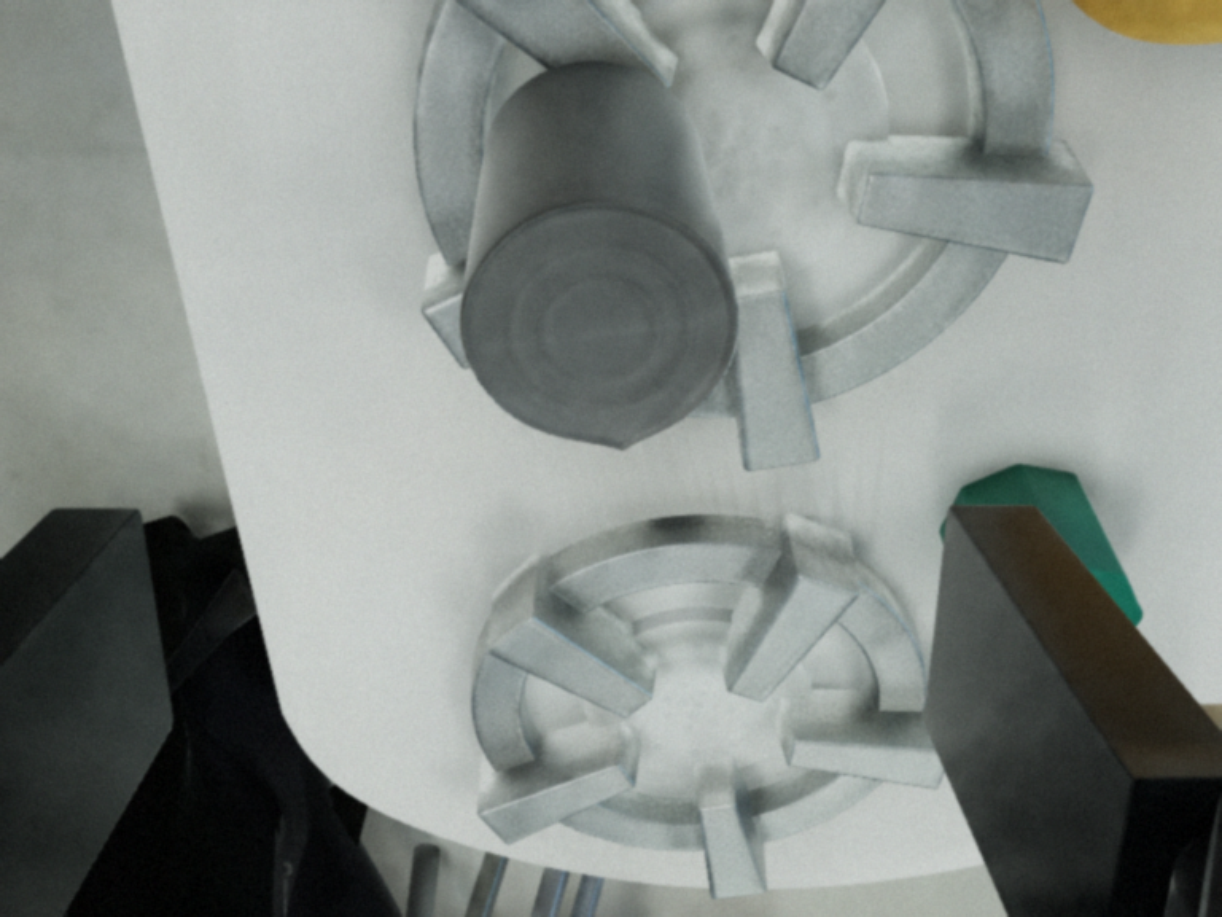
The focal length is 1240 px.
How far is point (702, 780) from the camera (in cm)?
37.0
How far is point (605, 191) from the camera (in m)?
0.18
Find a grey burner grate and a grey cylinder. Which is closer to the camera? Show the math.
Grey burner grate: pixel (626, 720), depth ≈ 36.5 cm
Grey cylinder: pixel (630, 314), depth ≈ 19.1 cm
Depths: 19.1 < 36.5
Closer: grey cylinder
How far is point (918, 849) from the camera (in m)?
0.41
